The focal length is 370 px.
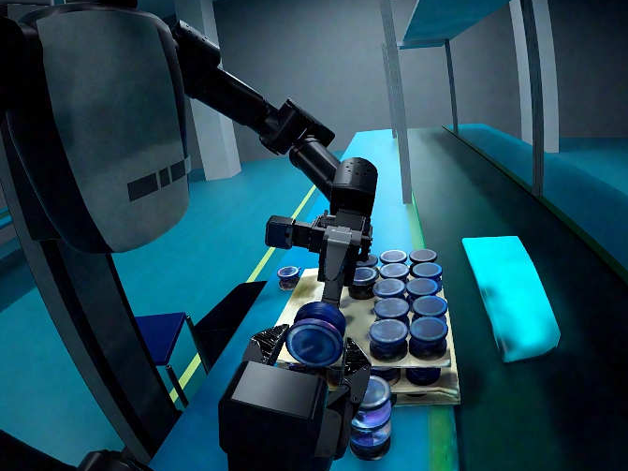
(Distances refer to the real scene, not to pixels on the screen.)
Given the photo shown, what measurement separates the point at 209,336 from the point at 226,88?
1.077m

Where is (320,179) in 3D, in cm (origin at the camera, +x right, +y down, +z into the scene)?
(1.3, -11.3, 73.5)

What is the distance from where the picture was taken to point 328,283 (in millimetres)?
530

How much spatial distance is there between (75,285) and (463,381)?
0.719 m

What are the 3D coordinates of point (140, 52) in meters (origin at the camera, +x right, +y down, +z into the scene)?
(-0.223, -0.237, 0.400)

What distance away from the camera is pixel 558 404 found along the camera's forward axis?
48.7cm

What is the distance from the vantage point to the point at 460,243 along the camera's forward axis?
1.120 m

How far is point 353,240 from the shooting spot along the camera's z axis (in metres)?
0.519

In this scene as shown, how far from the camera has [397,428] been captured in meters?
0.519

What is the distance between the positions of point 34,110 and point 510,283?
99.6 cm

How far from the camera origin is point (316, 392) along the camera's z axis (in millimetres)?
156

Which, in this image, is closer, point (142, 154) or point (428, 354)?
point (142, 154)

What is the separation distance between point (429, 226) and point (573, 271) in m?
0.556

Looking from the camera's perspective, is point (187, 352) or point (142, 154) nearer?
point (142, 154)

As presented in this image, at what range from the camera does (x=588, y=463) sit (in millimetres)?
365

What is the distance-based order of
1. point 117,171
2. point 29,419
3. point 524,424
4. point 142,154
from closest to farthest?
point 117,171, point 142,154, point 524,424, point 29,419

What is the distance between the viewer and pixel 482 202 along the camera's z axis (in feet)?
4.719
